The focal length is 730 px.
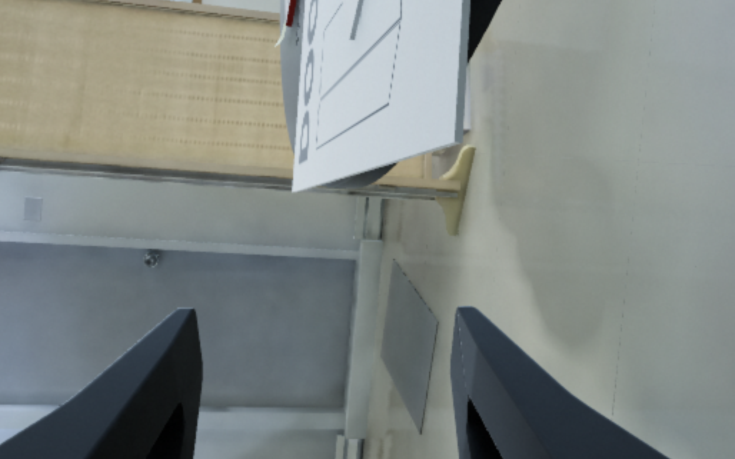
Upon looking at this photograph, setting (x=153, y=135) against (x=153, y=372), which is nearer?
(x=153, y=372)

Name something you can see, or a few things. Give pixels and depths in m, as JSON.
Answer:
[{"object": "light wooden panel", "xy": [220, 107], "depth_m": 2.029}, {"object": "white booklet", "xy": [385, 82], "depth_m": 0.230}]

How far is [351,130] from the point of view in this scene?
280mm

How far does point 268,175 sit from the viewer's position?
202.7 cm

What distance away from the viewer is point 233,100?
204.0 cm

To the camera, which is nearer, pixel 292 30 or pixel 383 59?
pixel 383 59

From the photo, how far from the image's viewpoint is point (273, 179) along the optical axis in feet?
6.740

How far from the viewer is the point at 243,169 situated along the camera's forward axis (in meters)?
2.014

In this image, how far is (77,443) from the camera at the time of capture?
0.073 metres

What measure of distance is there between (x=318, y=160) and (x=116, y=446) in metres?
0.285

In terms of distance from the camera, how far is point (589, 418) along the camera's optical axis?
0.079 metres

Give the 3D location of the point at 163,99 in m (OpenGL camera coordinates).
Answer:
(-0.566, 0.363, -1.995)

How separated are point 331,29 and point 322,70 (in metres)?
0.025

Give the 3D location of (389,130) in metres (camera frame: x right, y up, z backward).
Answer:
(0.007, 0.030, -0.221)

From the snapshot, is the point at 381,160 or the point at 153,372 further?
the point at 381,160

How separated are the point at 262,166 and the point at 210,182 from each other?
6.08 inches

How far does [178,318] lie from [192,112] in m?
1.985

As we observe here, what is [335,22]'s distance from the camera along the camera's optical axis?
1.095ft
